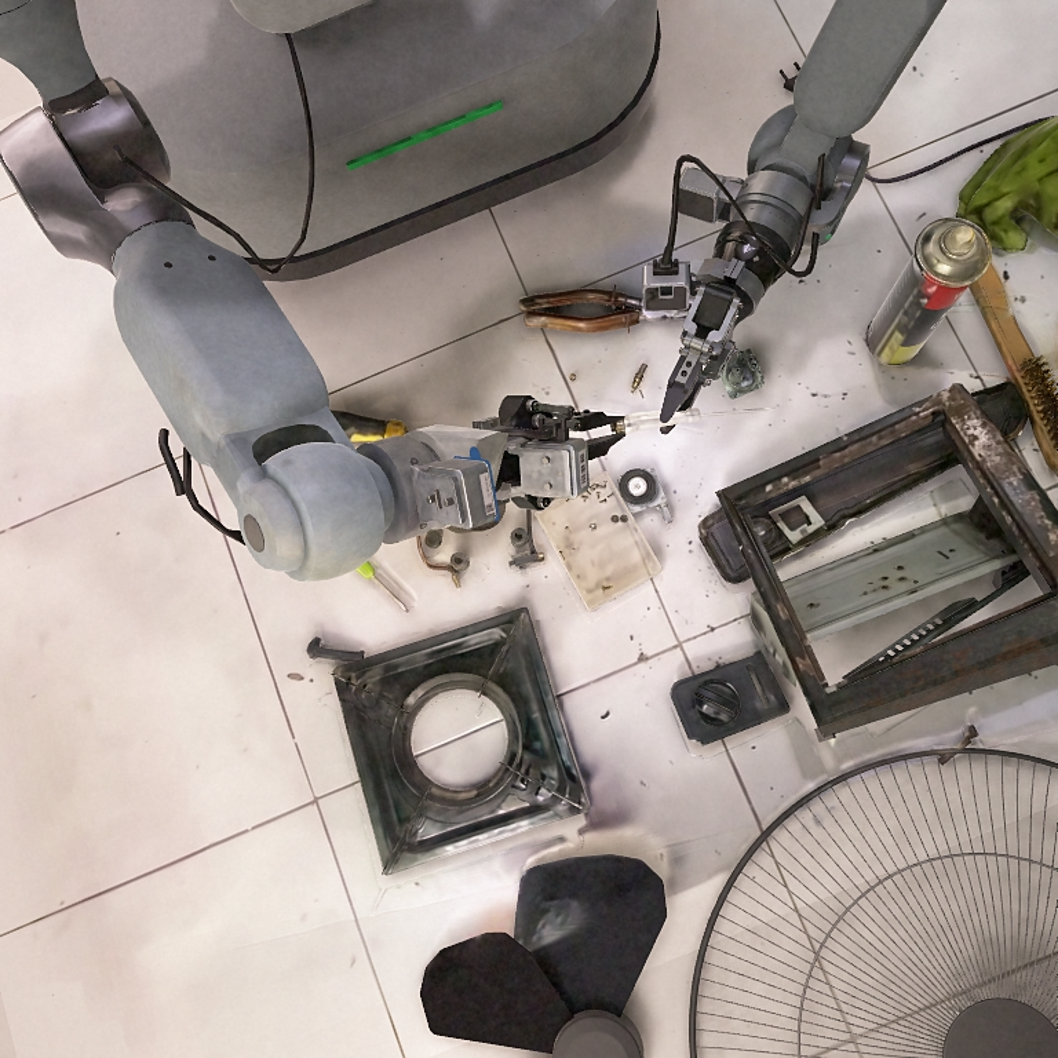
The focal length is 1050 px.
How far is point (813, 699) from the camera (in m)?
0.954
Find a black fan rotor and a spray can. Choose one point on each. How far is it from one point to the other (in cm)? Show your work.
Black fan rotor: at (619, 920), depth ≈ 101.3 cm
Spray can: at (916, 317), depth ≈ 101.2 cm
Offset in the image plane ≈ 65.1 cm
Depth offset = 101.3 - 101.2 = 0.1 cm
Distance = √(offset in the image plane² + depth offset²) = √(65.1² + 0.1²) = 65.1 cm
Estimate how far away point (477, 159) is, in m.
1.067
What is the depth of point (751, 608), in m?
1.085
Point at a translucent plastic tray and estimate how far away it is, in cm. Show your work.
Position in the image: (612, 546)
Edges: (562, 562), (634, 520)
Span in the image = √((634 - 562)² + (562 - 520)²) = 83 px
Actual span ≈ 8.9 cm
Depth = focal length · actual span / span in the image = 1050 · 8.9 / 83 = 112.6 cm
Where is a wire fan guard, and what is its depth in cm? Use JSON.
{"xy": [1020, 1039], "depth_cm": 91.8}
